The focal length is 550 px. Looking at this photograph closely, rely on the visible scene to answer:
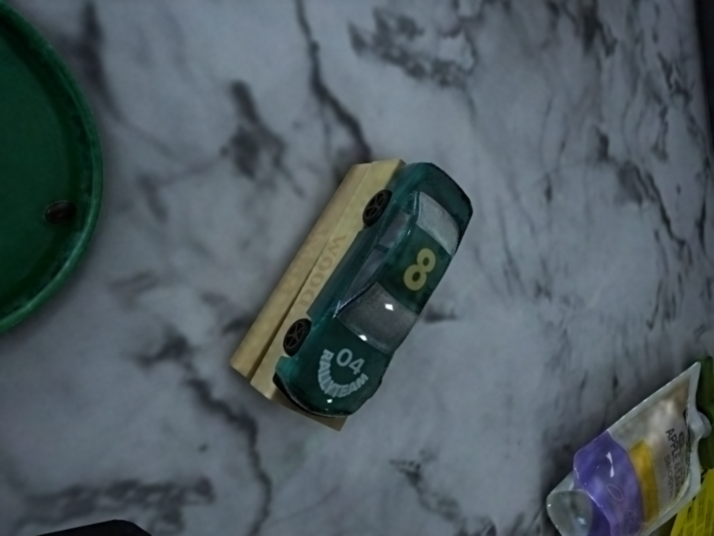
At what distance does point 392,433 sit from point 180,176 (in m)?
0.12

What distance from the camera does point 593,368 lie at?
10.29 inches

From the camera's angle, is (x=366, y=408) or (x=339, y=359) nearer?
(x=339, y=359)

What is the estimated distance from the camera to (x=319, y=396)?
0.444ft

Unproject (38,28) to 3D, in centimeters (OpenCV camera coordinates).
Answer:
(-7.6, -5.7, 13.1)

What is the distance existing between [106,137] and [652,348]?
27.3 cm

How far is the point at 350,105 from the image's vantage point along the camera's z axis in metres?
0.18

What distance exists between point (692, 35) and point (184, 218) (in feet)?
0.88

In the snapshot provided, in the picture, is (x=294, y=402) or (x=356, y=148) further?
(x=356, y=148)

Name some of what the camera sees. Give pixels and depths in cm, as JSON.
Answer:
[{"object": "coffee bean", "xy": [62, 208], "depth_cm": 13.3}, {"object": "tan block", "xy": [260, 345], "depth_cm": 15.5}, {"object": "fruit puree package", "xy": [638, 450], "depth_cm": 24.4}, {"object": "toy car", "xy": [431, 211], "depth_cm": 14.3}]

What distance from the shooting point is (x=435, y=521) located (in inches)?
8.57

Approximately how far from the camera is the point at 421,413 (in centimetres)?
20.8

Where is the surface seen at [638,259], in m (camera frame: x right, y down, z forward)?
(0.139, -0.004, 0.271)

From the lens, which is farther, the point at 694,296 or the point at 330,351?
the point at 694,296

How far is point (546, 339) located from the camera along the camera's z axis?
24.1 centimetres

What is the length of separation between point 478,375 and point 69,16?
181 millimetres

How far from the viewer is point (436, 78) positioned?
19.4 cm

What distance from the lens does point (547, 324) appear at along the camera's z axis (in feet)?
0.79
